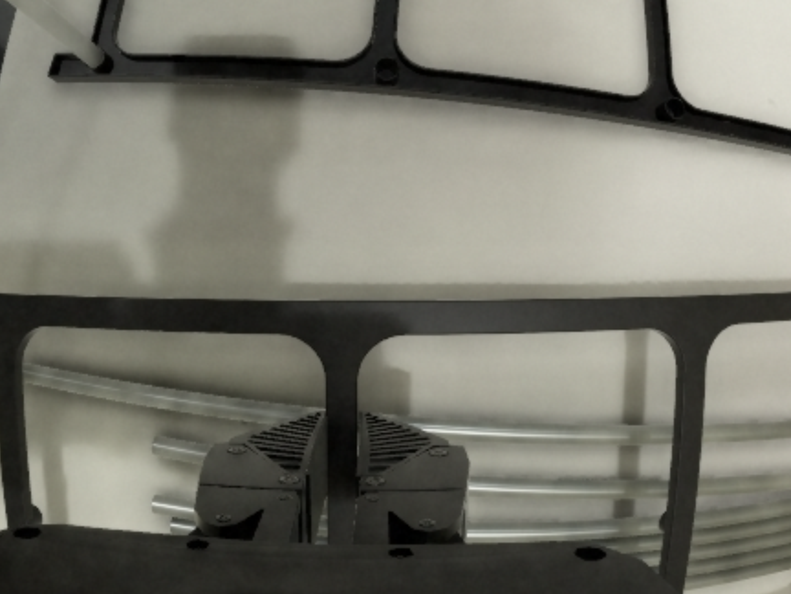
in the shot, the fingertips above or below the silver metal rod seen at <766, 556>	above
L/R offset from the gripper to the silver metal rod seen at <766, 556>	right: 21.5 cm
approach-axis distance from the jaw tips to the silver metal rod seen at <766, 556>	3.3 cm
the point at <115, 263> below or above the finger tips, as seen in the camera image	above
